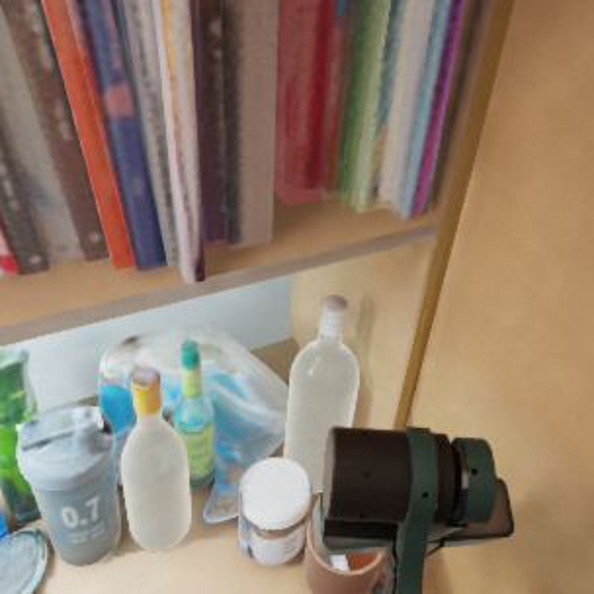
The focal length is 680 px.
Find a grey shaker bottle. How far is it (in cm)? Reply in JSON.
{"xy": [86, 518], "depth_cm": 74.1}
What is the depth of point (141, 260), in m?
0.517
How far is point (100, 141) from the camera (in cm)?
45.3
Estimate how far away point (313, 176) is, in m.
0.606
